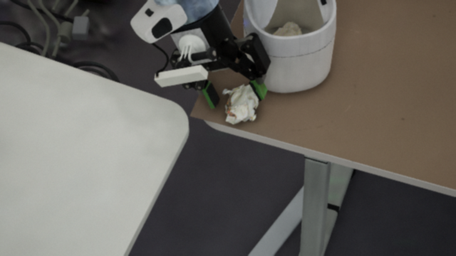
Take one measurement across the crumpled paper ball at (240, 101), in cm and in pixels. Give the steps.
Actual span ~ 5.4 cm
Endpoints: (239, 86), (243, 121)
Span in the image = sqrt((243 - 239)**2 + (121 - 86)**2) = 35 px
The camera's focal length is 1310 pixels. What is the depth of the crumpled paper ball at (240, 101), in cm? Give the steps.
Depth = focal length * actual span / span in the image = 1310 * 5.4 / 35 = 202.1 cm
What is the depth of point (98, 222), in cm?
189.1
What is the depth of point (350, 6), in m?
2.107
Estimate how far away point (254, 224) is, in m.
2.917
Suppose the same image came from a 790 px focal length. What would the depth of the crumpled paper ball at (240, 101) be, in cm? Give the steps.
Depth = focal length * actual span / span in the image = 790 * 5.4 / 35 = 121.9 cm
